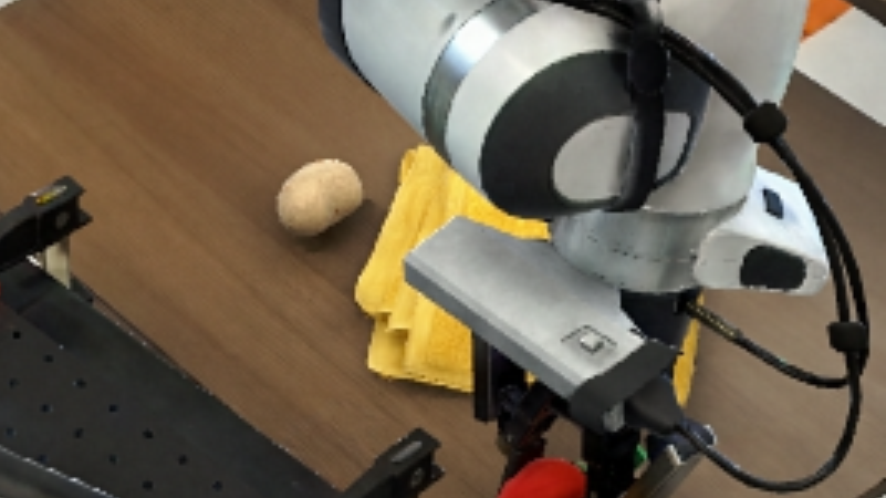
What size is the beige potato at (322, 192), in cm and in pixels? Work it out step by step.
Real span ~ 5.2 cm
Opposite edges: (280, 218), (354, 174)
Span in the image = sqrt((354 - 280)**2 + (218 - 174)**2) = 86 px
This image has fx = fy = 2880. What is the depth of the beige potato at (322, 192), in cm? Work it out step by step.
Depth = focal length * real span / span in the image = 2880 * 5.2 / 86 = 174.1 cm
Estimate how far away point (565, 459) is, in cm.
155.2
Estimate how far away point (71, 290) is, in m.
1.560
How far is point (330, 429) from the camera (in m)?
1.573
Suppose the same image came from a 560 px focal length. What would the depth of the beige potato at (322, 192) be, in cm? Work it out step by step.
Depth = focal length * real span / span in the image = 560 * 5.2 / 86 = 33.9 cm
